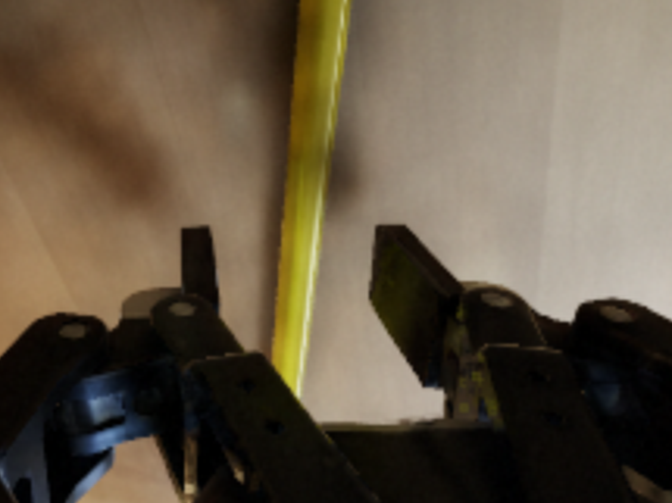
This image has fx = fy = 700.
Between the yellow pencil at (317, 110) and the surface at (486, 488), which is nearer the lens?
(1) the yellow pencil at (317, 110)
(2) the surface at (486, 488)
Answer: (2) the surface at (486, 488)
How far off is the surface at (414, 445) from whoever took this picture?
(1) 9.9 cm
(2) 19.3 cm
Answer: (1) 9.9 cm
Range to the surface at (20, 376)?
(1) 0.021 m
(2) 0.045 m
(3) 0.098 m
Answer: (3) 0.098 m
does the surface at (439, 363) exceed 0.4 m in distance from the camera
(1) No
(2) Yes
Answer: (1) No
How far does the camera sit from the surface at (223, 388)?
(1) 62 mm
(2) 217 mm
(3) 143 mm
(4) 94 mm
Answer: (4) 94 mm
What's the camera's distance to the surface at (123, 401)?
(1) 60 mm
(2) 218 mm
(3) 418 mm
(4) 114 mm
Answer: (4) 114 mm
